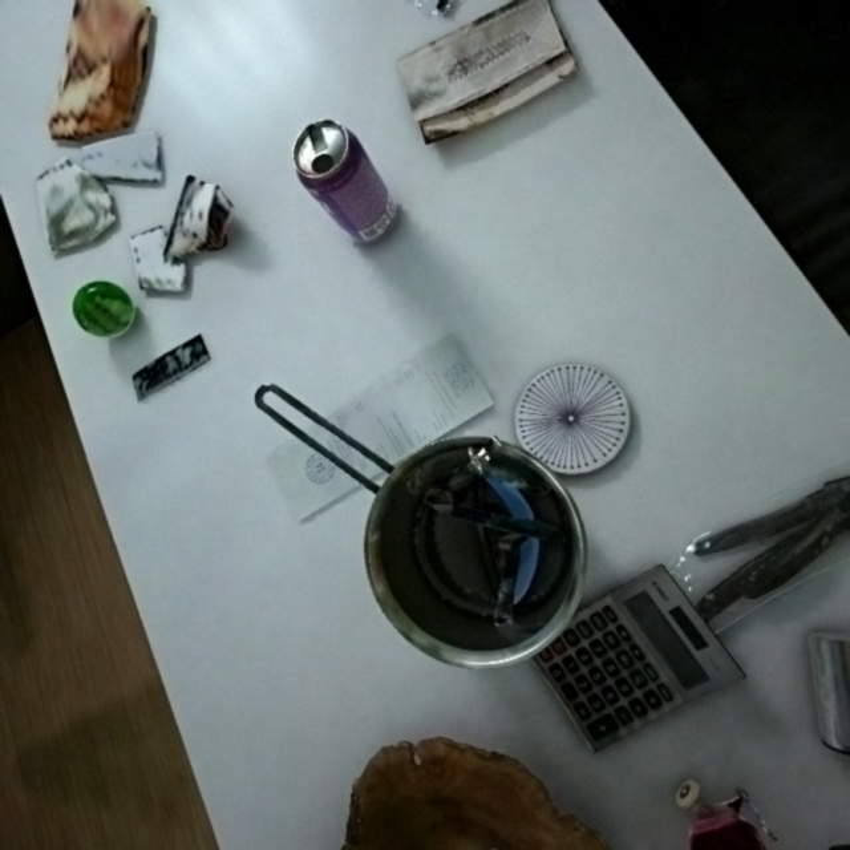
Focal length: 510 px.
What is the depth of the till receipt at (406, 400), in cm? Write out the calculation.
Actual size ~ 8.5 cm
Opposite edges: (389, 375), (433, 440)
Size in pixels = sqrt((433 - 389)**2 + (440 - 375)**2) = 78 px
Distance = focal length * actual size / size in pixels = 510 * 8.5 / 78 = 55.6 cm
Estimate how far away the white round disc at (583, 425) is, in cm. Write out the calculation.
Actual size ~ 10.3 cm
Opposite edges: (528, 384), (618, 452)
Size in pixels = sqrt((618 - 528)**2 + (452 - 384)**2) = 113 px
Distance = focal length * actual size / size in pixels = 510 * 10.3 / 113 = 46.5 cm
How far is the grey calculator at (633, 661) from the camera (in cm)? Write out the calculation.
Actual size ~ 14.2 cm
Opposite edges: (563, 708), (703, 617)
Size in pixels = sqrt((703 - 563)**2 + (708 - 617)**2) = 167 px
Distance = focal length * actual size / size in pixels = 510 * 14.2 / 167 = 43.4 cm
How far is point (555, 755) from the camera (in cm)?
45.7
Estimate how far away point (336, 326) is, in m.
0.57
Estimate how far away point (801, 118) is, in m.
0.66
